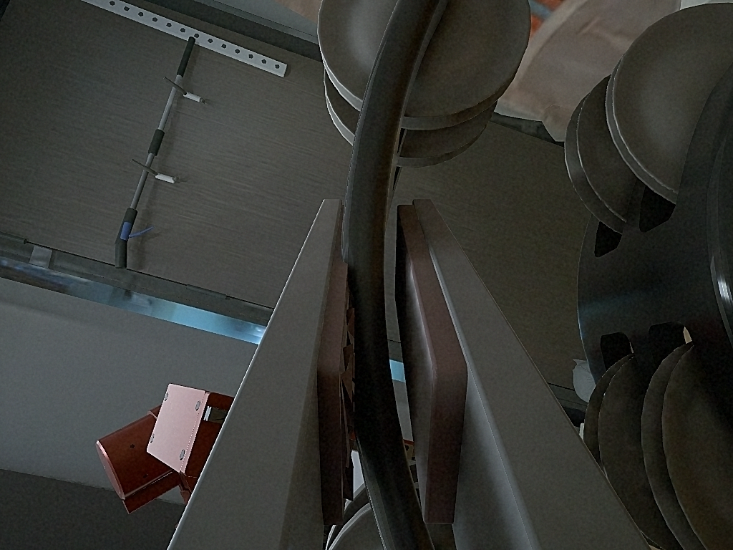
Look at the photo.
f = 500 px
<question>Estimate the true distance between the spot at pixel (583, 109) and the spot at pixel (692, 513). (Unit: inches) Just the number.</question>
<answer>3</answer>
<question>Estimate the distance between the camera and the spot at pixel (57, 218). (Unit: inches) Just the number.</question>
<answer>60</answer>
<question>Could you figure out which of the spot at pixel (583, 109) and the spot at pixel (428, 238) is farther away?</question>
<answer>spot at pixel (583, 109)</answer>
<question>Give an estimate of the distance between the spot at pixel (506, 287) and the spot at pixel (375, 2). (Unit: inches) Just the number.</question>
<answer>70</answer>
